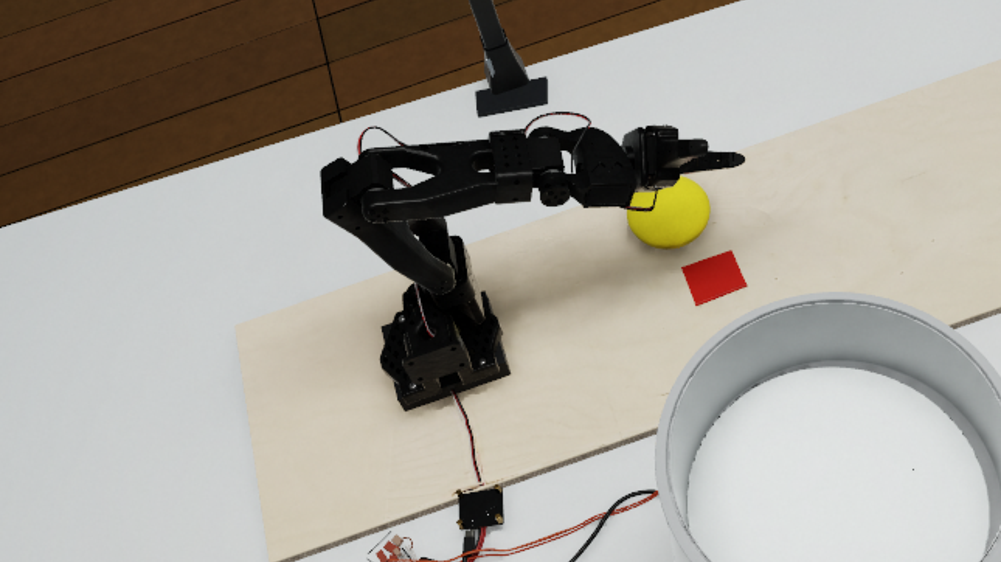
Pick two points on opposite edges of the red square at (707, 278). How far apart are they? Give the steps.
Real size ≈ 4.8 cm
Endpoints: (689, 286), (738, 267)
Size in pixels = √((738 − 689)² + (286 − 267)²) = 53 px
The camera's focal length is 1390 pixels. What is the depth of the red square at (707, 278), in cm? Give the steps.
Depth = focal length × real size ÷ size in pixels = 1390 × 4.8 ÷ 53 = 125.9 cm
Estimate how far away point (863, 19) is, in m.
1.415
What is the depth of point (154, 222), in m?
1.431
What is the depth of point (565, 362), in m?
1.227
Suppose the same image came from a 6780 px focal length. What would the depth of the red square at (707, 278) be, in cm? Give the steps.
Depth = focal length × real size ÷ size in pixels = 6780 × 4.8 ÷ 53 = 614.0 cm
